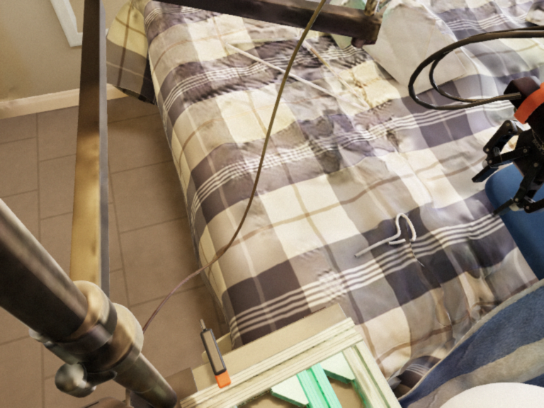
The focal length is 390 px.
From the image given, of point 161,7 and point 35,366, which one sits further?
point 35,366

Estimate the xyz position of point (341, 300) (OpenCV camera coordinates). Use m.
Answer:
(0.126, 0.174, 0.706)

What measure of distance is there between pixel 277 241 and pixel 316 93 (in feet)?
1.453

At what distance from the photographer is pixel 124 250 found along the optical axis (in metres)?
1.550

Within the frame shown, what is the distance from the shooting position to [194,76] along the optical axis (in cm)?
102.4

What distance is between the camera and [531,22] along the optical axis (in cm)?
127.1

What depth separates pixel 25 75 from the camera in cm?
177.3

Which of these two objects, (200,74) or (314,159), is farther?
(200,74)

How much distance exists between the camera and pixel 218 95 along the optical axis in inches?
38.80

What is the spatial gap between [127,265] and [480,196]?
1239 millimetres

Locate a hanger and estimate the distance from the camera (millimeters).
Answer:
(365, 251), 754 millimeters

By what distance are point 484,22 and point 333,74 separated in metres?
0.588

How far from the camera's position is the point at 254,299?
74.1 cm

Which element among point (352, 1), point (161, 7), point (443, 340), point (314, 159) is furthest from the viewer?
point (161, 7)

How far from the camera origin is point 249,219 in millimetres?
808

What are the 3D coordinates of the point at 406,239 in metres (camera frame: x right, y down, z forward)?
(0.268, 0.070, 0.778)

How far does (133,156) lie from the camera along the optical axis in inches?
71.29

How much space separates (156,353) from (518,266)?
1.123 metres
